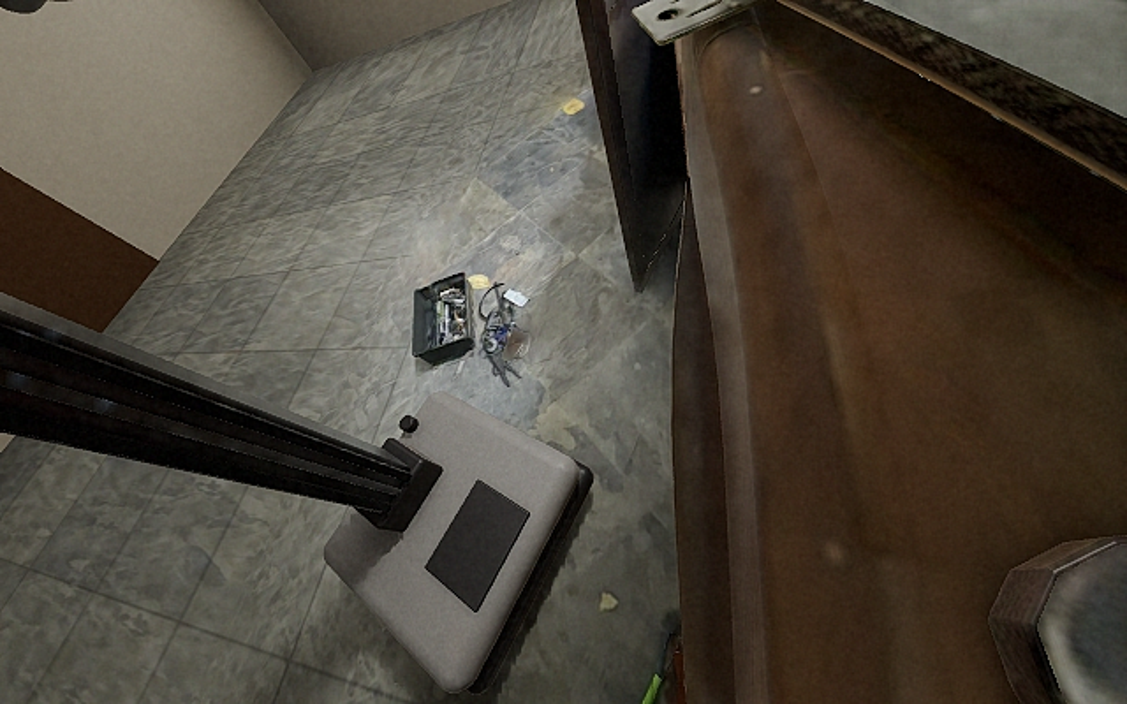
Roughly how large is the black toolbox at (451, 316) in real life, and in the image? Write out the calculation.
Physical span ≈ 22.9 cm
Opposite edges: (412, 320), (475, 315)
Apparent span = √((475 - 412)² + (320 - 315)²) = 63 px
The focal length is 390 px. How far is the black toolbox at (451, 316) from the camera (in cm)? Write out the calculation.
Distance = focal length · physical span / apparent span = 390 · 22.9 / 63 = 141.8 cm
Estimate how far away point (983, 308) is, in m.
0.093
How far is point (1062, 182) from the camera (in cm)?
10.3
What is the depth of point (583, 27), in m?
0.641
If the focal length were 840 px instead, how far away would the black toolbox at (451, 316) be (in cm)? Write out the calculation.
Distance = focal length · physical span / apparent span = 840 · 22.9 / 63 = 305.3 cm
